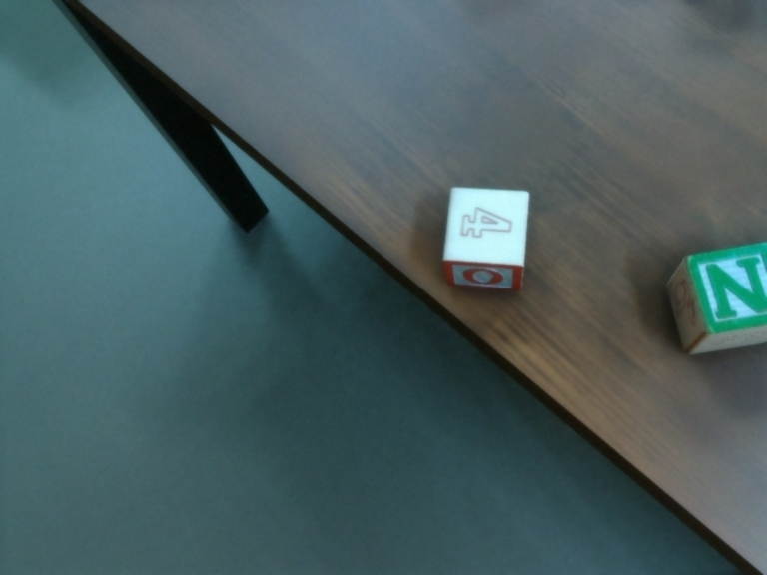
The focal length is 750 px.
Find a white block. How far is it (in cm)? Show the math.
Pixel: (480, 219)
Edges: (481, 288), (489, 188)
Size in pixels = √((489 − 481)² + (288 − 188)²) = 100 px
Real size ≈ 4.1 cm
Distance from the camera = focal length × real size / size in pixels = 750 × 4.1 / 100 = 30.7 cm
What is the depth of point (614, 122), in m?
0.319
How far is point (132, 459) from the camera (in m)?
1.067
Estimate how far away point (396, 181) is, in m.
0.324
